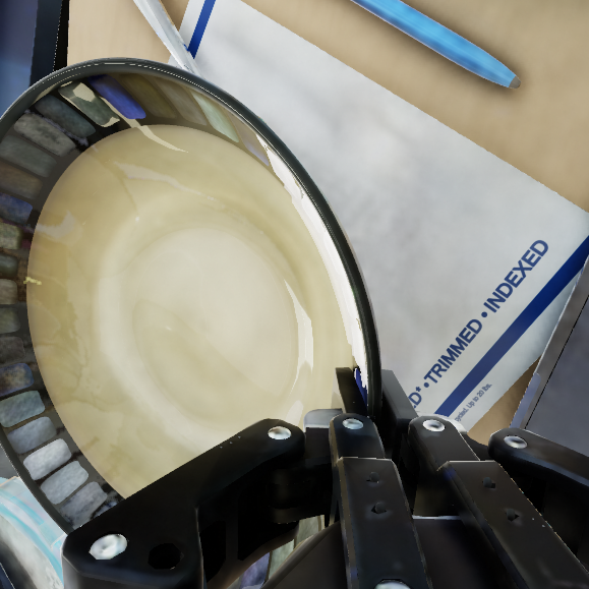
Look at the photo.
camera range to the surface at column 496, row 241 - 8.7in
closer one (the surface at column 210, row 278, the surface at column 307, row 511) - the surface at column 307, row 511
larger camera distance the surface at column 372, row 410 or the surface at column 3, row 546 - the surface at column 3, row 546
